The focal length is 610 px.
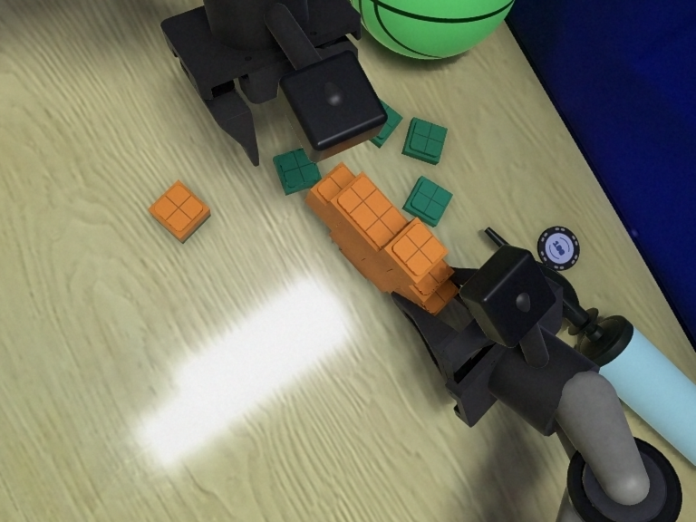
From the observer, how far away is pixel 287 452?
18.67 inches

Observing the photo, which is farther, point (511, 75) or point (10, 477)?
point (511, 75)

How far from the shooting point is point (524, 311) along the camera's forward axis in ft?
1.095

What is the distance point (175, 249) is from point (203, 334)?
0.070m

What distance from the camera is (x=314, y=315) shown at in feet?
1.610

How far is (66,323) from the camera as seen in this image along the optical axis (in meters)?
0.455

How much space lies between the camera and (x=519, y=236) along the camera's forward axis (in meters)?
0.533

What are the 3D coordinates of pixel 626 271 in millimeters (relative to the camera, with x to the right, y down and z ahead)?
(252, 9, 549)

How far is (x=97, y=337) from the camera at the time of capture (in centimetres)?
45.8

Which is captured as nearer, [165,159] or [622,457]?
[622,457]

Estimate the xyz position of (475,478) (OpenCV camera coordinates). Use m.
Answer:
(0.105, 0.179, 0.500)

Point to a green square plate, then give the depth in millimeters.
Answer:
(431, 206), 505 millimeters

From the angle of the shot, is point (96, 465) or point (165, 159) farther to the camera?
point (165, 159)

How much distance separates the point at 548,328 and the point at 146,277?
0.992 ft

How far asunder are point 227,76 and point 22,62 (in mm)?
244

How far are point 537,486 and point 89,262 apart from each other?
40.6cm

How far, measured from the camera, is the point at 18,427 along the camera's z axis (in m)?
0.441

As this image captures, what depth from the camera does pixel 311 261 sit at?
19.51 inches
